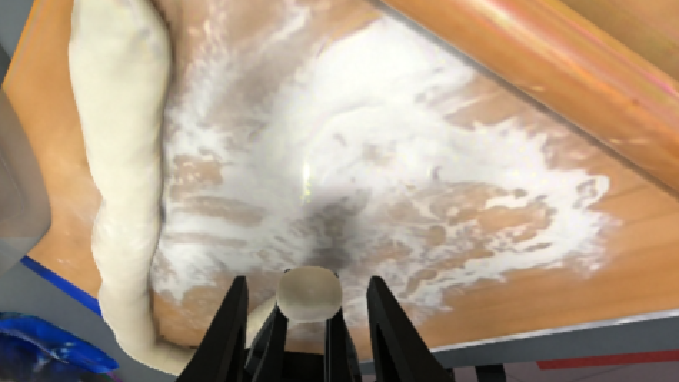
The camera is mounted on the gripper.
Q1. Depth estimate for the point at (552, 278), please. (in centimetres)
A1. 20.5 cm

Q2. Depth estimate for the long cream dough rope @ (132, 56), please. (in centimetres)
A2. 11.3 cm

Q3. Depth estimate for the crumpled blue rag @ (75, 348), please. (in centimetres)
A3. 41.8 cm

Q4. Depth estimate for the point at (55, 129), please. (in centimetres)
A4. 16.6 cm

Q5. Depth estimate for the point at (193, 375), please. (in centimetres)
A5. 7.4 cm

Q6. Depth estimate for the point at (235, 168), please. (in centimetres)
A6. 17.4 cm

